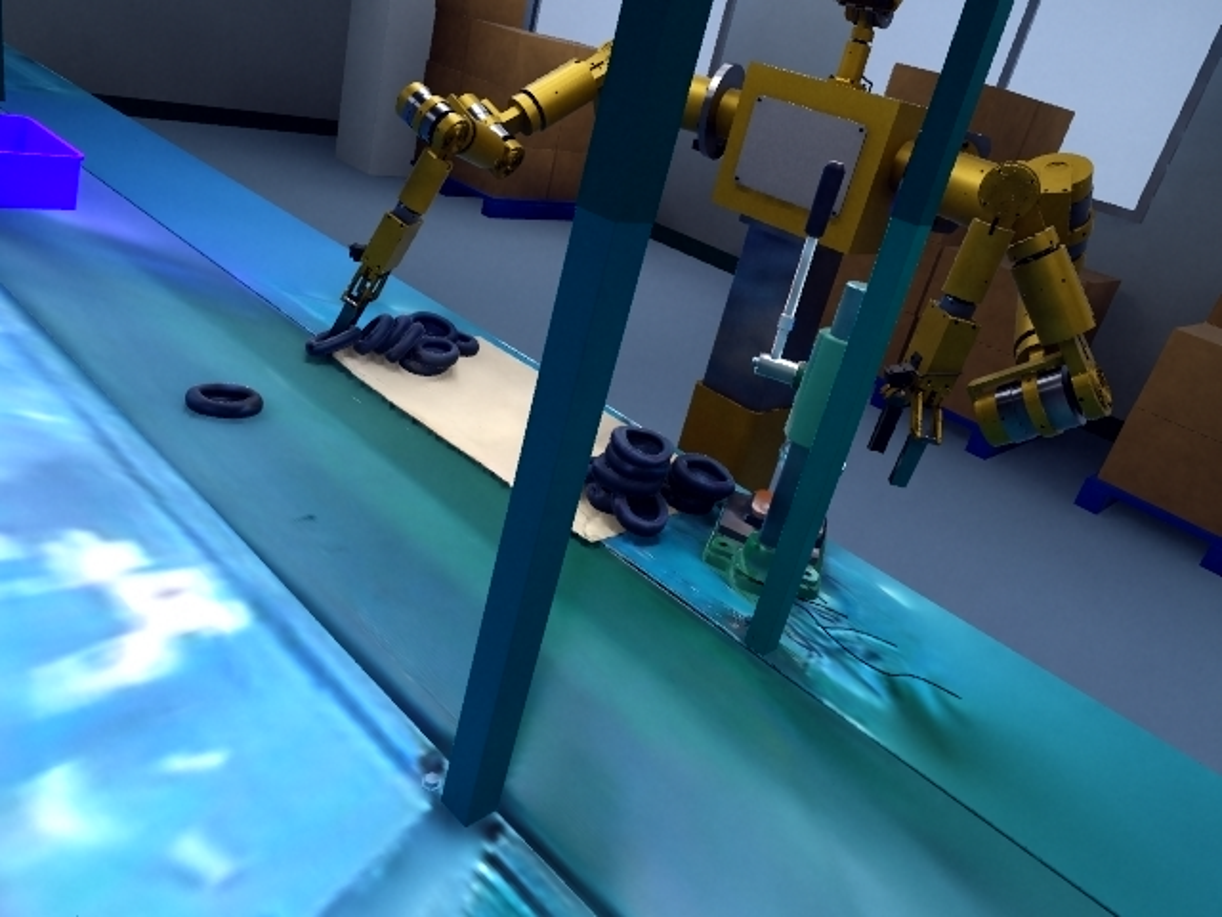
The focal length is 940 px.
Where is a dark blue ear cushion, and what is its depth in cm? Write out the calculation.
Pixel: (426, 346)
Edges: (410, 352), (460, 352)
Size in pixels = 460 - 410 = 50 px
Real size ≈ 8.3 cm
Depth = focal length * real size / size in pixels = 940 * 8.3 / 50 = 156.0 cm
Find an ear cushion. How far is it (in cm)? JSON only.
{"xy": [650, 516], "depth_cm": 127.6}
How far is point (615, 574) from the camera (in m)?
1.165
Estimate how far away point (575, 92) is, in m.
1.737
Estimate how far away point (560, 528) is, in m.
0.657
